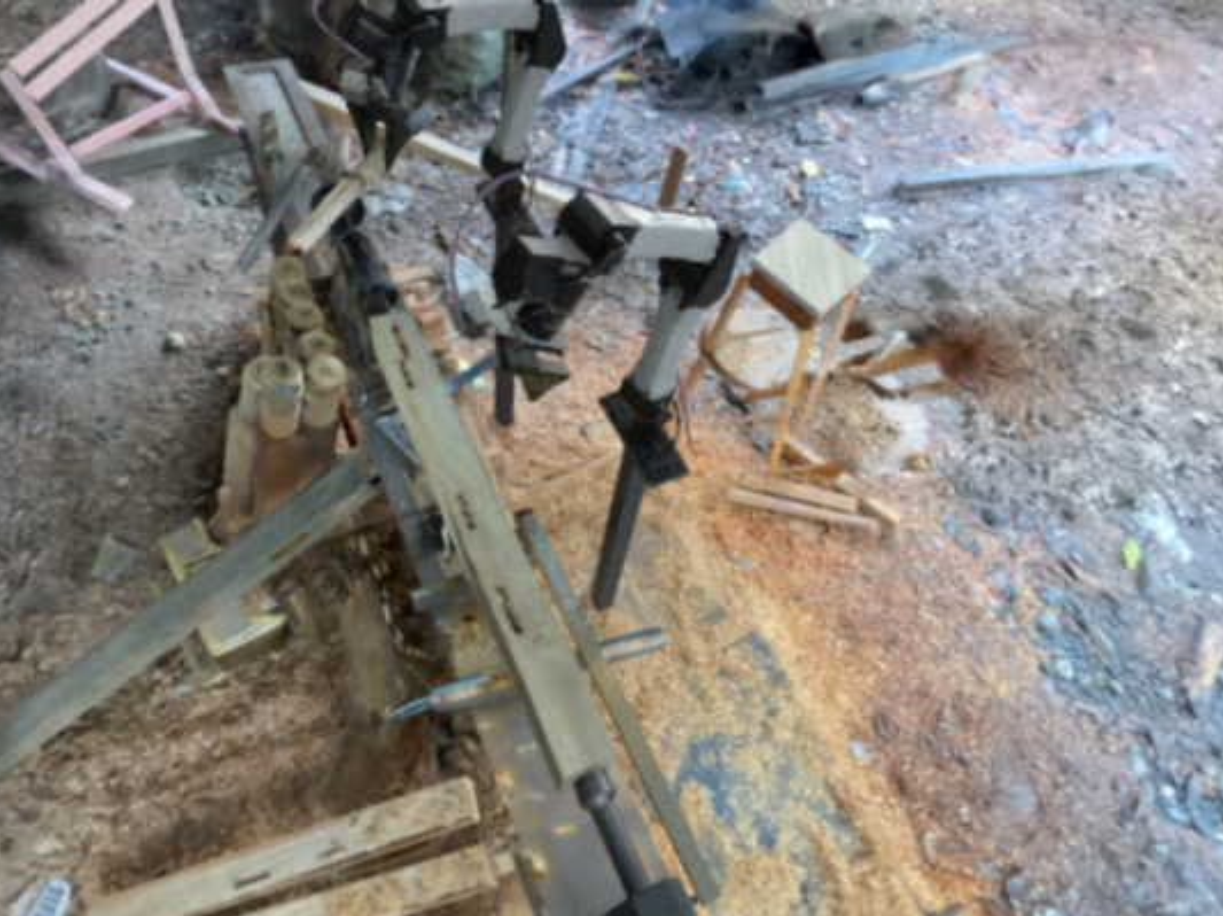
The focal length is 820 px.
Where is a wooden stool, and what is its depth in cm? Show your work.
Location: (813, 262)
Opposite edges: (712, 316), (827, 366)
Apparent size = √((827 - 712)² + (366 - 316)²) = 125 px
True size ≈ 34.3 cm
Distance from the camera = focal length × true size / apparent size = 820 × 34.3 / 125 = 225.0 cm
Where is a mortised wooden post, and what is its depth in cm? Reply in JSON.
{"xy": [416, 382], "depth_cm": 125.0}
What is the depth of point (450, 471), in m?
1.161
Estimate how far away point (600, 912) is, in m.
1.040
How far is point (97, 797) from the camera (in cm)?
174.1
